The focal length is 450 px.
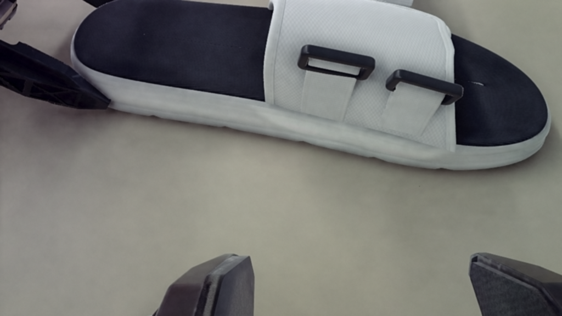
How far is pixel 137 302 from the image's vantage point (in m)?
0.190

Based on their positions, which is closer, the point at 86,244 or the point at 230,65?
the point at 86,244

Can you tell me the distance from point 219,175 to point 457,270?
0.403 ft

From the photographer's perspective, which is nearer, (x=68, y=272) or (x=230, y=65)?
(x=68, y=272)

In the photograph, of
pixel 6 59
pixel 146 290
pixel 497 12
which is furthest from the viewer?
pixel 497 12

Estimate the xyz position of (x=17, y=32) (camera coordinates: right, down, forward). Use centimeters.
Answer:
(-18.0, -8.6, 30.4)

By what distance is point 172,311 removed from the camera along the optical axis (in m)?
0.068

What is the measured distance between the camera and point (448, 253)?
0.206 meters

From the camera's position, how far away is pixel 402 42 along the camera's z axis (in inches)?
8.24

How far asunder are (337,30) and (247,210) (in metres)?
0.095

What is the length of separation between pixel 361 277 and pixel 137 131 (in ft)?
0.473

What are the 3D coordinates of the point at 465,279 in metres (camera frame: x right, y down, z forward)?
(0.082, 0.054, 0.198)

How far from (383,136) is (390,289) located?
74 millimetres

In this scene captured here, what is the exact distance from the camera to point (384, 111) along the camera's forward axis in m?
0.214

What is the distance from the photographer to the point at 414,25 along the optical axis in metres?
0.221

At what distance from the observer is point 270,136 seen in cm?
24.9

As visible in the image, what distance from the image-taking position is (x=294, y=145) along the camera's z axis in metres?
0.245

